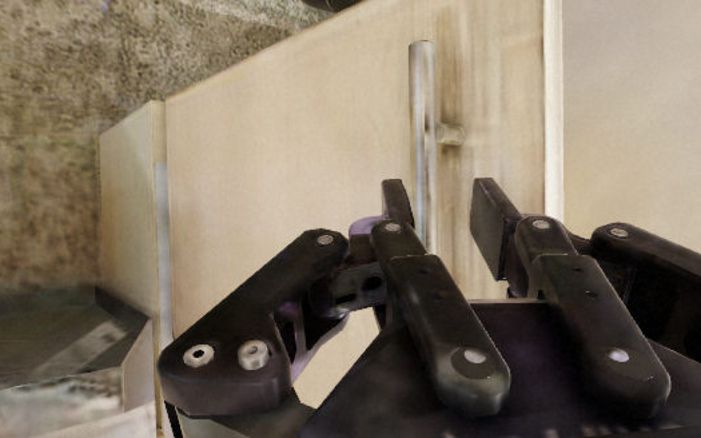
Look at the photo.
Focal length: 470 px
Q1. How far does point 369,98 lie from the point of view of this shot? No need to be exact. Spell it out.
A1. Eleven inches.

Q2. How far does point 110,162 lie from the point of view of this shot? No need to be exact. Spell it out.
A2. Twenty-six inches.

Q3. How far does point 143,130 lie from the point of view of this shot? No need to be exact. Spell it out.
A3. Twenty-one inches.

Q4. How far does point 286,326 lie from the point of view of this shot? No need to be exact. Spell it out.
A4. Four inches.

